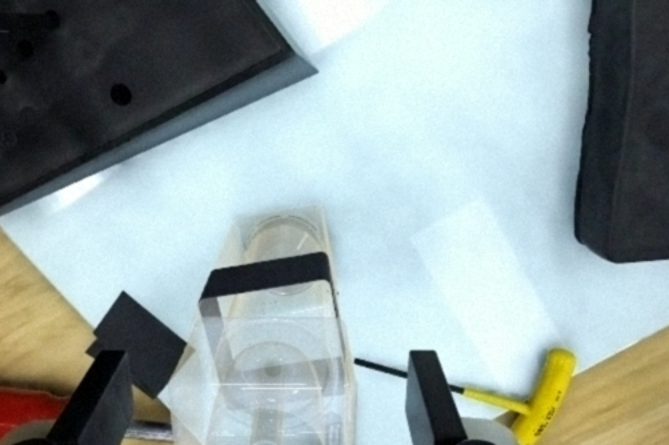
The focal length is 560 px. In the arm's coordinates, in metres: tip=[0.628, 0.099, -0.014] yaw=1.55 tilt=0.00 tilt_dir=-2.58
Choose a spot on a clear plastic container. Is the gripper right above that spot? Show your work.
Clear plastic container: pixel (267, 305)
Where the gripper would land: (273, 348)
Offset right in the picture ≈ -0.002 m
Offset up in the picture ≈ 0.013 m
Picture right, in the arm's axes = (cos(yaw), sin(yaw)) = (cos(1.55), sin(1.55)) = (0.021, 1.000)
Picture up, in the arm's axes = (-sin(yaw), cos(yaw)) = (-1.000, 0.021)
Move = offset right × picture right + offset up × picture up = -0.002 × (0.021, 1.000) + 0.013 × (-1.000, 0.021) = (-0.013, -0.002) m
Target = tip + move = (0.628, 0.099) + (-0.013, -0.002) = (0.615, 0.097) m
Length of the move = √((-0.013)² + (-0.002)²) = 0.013 m
Lined up (within 0.02 m)? 0.013 < 0.02, so yes
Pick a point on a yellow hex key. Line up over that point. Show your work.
Yellow hex key: pixel (536, 424)
Where the gripper would land: (273, 348)
Offset right in the picture ≈ 0.135 m
Offset up in the picture ≈ -0.107 m
Picture right, in the arm's axes = (cos(yaw), sin(yaw)) = (cos(1.55), sin(1.55)) = (0.021, 1.000)
Picture up, in the arm's axes = (-sin(yaw), cos(yaw)) = (-1.000, 0.021)
Move = offset right × picture right + offset up × picture up = 0.135 × (0.021, 1.000) + (-0.107) × (-1.000, 0.021) = (0.110, 0.133) m
Target = tip + move = (0.628, 0.099) + (0.110, 0.133) = (0.738, 0.232) m
Length of the move = √(0.110² + 0.133²) = 0.173 m
Lined up to begin with (within 0.02 m)? 0.173 ≥ 0.02, so no
